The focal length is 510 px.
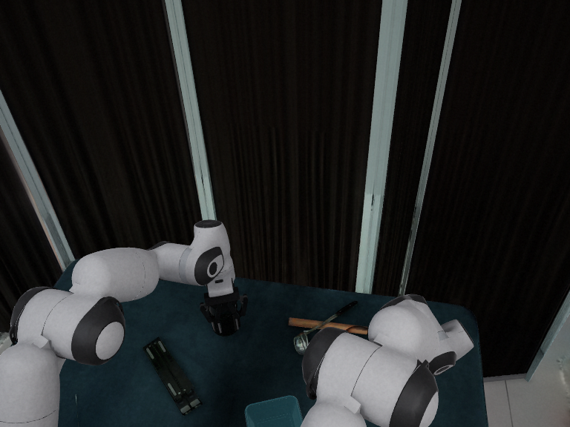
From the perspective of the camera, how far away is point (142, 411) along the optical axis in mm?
1402

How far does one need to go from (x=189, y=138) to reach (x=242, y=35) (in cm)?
44.6

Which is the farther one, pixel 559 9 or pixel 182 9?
pixel 182 9

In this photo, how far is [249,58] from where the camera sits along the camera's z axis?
1.583m

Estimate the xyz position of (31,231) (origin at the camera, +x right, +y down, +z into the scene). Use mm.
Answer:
(-961, 69, 1935)

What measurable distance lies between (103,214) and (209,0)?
90.6cm

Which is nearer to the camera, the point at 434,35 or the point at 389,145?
the point at 434,35

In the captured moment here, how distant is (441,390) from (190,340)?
0.749 m

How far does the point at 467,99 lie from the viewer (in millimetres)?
1282

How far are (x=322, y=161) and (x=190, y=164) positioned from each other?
1.631 feet

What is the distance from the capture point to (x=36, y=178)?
69.61 inches

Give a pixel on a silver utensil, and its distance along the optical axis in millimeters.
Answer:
(303, 340), 1520 millimeters

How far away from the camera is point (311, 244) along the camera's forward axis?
6.750ft

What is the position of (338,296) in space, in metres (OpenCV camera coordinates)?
(0.175, 0.275, 1.682)

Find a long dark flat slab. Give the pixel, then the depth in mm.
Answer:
(174,383), 1447 mm

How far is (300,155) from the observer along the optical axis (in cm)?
178.1

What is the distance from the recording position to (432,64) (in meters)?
1.273

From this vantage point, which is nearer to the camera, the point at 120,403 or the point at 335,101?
the point at 120,403

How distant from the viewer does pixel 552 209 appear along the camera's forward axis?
1.568 meters
